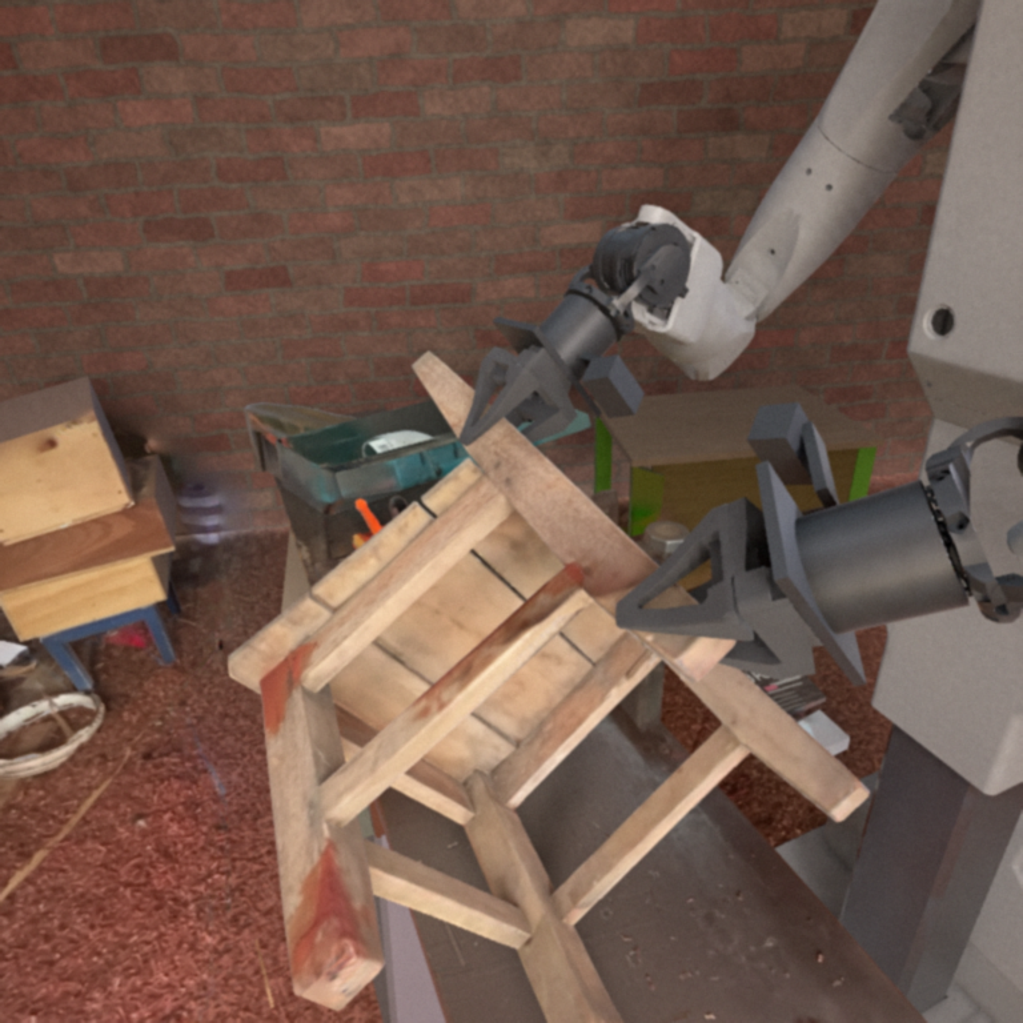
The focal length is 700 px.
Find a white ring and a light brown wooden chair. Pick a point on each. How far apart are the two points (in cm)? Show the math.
White ring: at (81, 741), depth ≈ 188.5 cm
Light brown wooden chair: at (452, 633), depth ≈ 58.7 cm
Offset across the image ≈ 122.0 cm
Depth offset = 188.5 - 58.7 = 129.8 cm
Total distance = √(offset across the image² + depth offset²) = √(122.0² + 129.8²) = 178.1 cm
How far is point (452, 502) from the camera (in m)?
0.531
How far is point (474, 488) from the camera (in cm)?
52.6
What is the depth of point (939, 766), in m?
0.839
